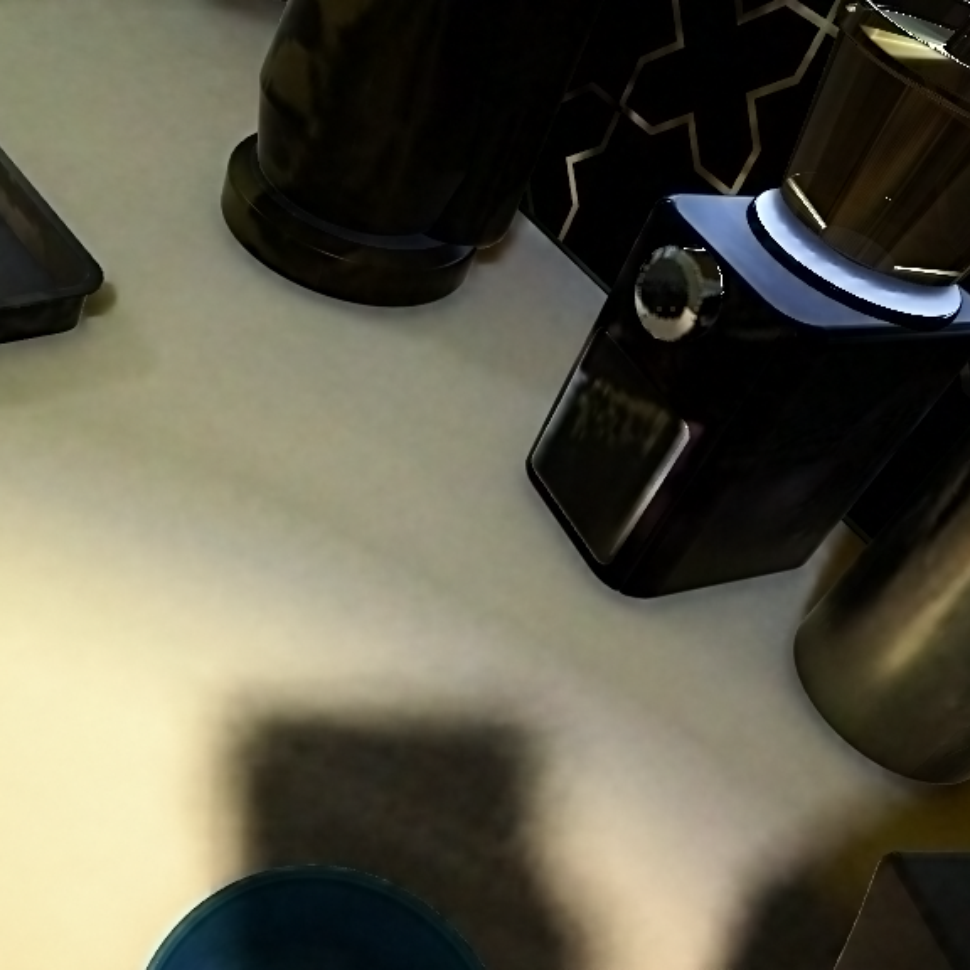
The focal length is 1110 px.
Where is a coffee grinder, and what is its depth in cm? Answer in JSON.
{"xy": [681, 369], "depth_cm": 48.6}
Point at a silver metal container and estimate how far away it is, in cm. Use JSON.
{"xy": [937, 612], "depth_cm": 47.2}
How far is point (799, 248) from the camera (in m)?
0.487
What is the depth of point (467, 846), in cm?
42.5
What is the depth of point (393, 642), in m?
0.488
